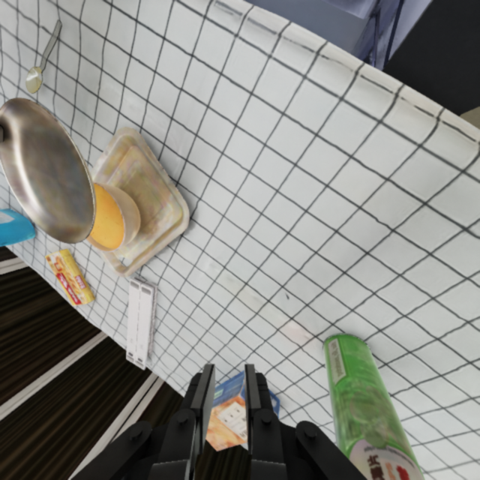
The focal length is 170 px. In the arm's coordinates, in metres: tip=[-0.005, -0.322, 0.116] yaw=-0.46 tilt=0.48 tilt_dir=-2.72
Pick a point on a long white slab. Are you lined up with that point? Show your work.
Long white slab: at (140, 300)
Going straight down, the gripper lands at: (269, 270)
Error right in the image ~ -0.272 m
Error up in the image ~ -0.110 m
Image right, in the arm's axes = (cos(yaw), sin(yaw)) = (cos(-0.46), sin(-0.46)) = (0.896, -0.444)
Image up, in the arm's axes = (-sin(yaw), cos(yaw)) = (0.444, 0.896)
Move = error right * image right + error up * image up = -0.272 * (0.896, -0.444) + (-0.110) * (0.444, 0.896) = (-0.293, 0.022) m
New position = tip + move = (-0.005, -0.322) + (-0.293, 0.022) = (-0.298, -0.300) m
Length of the move = sqrt((-0.293)**2 + 0.022**2) = 0.294 m
Lined up (within 0.02 m)? 0.294 >= 0.02, so no
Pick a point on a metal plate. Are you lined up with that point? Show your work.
Metal plate: at (58, 171)
Going straight down, the gripper lands at: (269, 270)
Error right in the image ~ -0.213 m
Error up in the image ~ 0.143 m
Image right, in the arm's axes = (cos(yaw), sin(yaw)) = (cos(-0.46), sin(-0.46)) = (0.896, -0.444)
Image up, in the arm's axes = (-sin(yaw), cos(yaw)) = (0.444, 0.896)
Move = error right * image right + error up * image up = -0.213 * (0.896, -0.444) + 0.143 * (0.444, 0.896) = (-0.127, 0.223) m
New position = tip + move = (-0.005, -0.322) + (-0.127, 0.223) = (-0.132, -0.099) m
Length of the move = sqrt((-0.127)**2 + 0.223**2) = 0.257 m
Lined up (within 0.02 m)? 0.257 >= 0.02, so no
